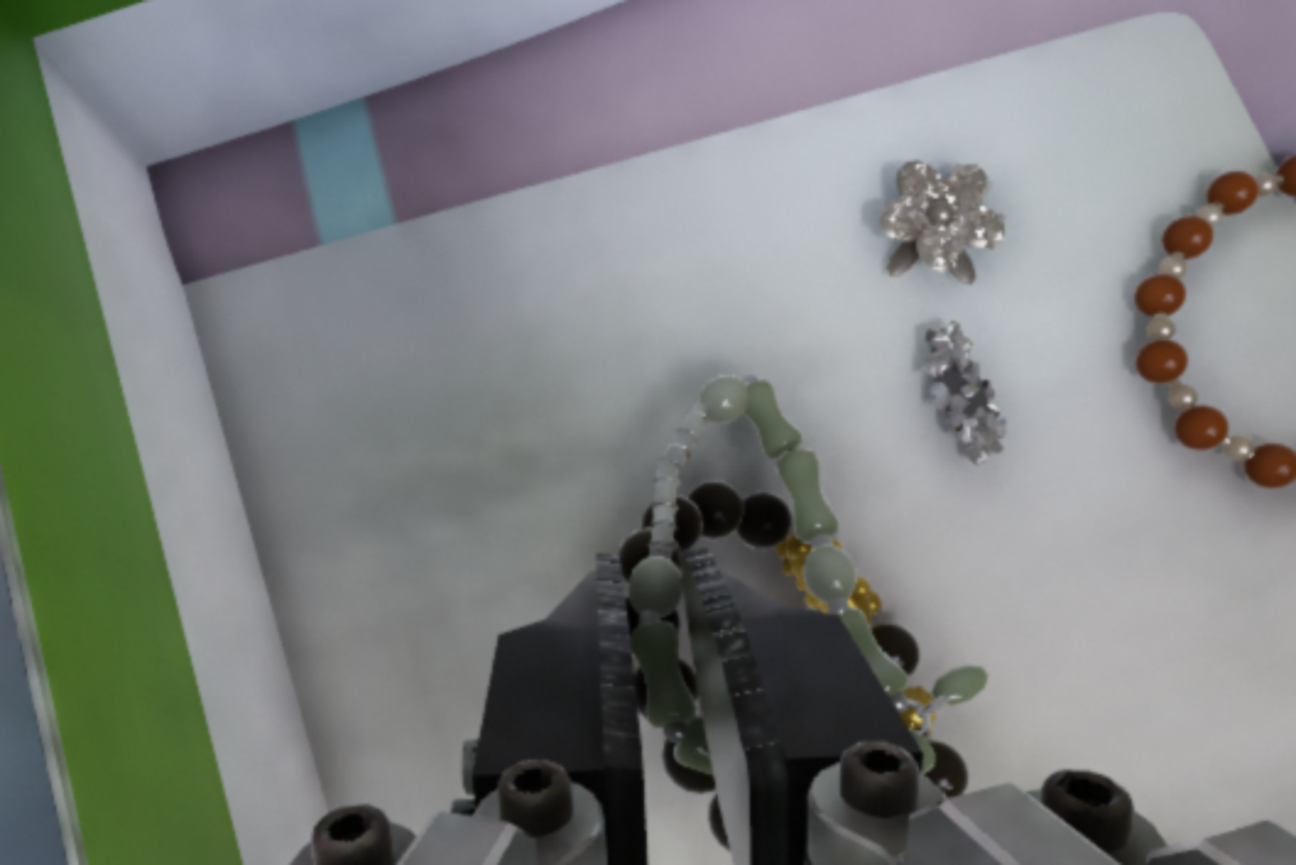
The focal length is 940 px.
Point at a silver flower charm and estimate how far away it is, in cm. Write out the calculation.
Location: (946, 207)
Edges: (879, 215), (1003, 227)
Span in the image = √((1003 - 879)² + (227 - 215)²) = 125 px
Actual span ≈ 2.1 cm
Distance from the camera = focal length × actual span / span in the image = 940 × 2.1 / 125 = 15.8 cm
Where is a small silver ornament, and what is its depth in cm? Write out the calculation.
Location: (964, 417)
Edges: (928, 330), (997, 453)
Span in the image = √((997 - 928)² + (453 - 330)²) = 141 px
Actual span ≈ 2.4 cm
Distance from the camera = focal length × actual span / span in the image = 940 × 2.4 / 141 = 16.0 cm
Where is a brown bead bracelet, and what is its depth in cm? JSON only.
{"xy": [1177, 243], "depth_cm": 16.3}
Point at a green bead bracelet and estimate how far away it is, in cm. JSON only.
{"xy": [748, 395], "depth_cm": 14.6}
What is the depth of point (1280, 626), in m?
0.15
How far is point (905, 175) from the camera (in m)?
0.17
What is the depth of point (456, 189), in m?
0.18
